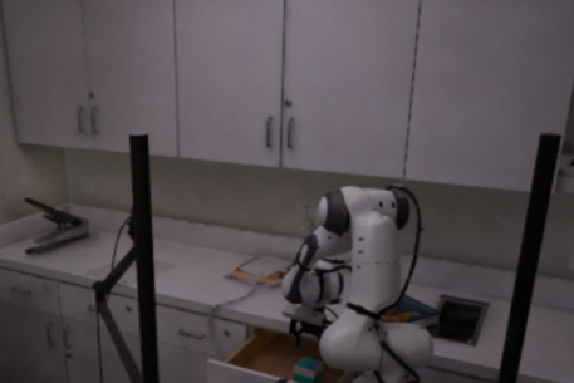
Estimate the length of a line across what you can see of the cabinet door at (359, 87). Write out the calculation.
Real size ≈ 43.7 cm
Edges: (283, 85), (411, 89)
Size in pixels = √((411 − 283)² + (89 − 85)²) = 128 px
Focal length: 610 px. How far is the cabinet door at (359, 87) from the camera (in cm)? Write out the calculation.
Depth = focal length × real size ÷ size in pixels = 610 × 43.7 ÷ 128 = 208.3 cm
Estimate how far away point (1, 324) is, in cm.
287.1
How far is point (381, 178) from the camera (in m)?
2.403
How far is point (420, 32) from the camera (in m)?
1.878
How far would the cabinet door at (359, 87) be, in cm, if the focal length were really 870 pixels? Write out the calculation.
Depth = focal length × real size ÷ size in pixels = 870 × 43.7 ÷ 128 = 297.0 cm
